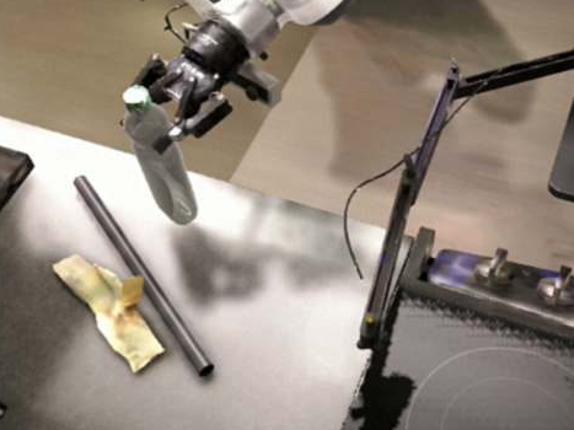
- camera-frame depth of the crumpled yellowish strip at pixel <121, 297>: 1.03 meters
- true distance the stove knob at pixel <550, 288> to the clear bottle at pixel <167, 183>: 0.50 meters
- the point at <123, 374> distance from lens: 0.98 meters
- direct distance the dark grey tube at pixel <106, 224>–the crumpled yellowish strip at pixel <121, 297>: 0.13 meters
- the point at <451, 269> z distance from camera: 1.05 meters
